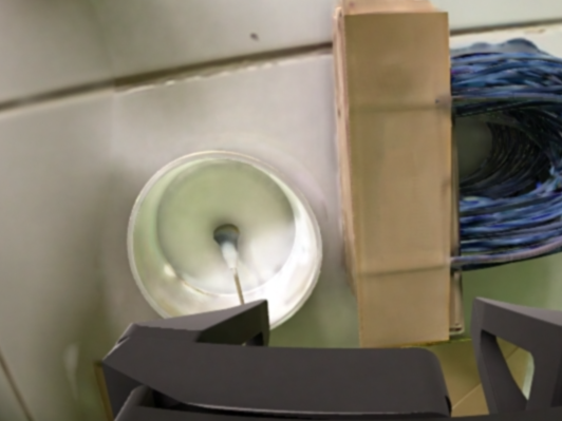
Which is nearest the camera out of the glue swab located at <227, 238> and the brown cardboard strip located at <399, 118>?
The brown cardboard strip.
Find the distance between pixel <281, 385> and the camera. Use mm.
99 mm.
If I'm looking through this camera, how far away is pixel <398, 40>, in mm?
210 mm.
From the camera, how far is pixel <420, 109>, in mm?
217 mm.
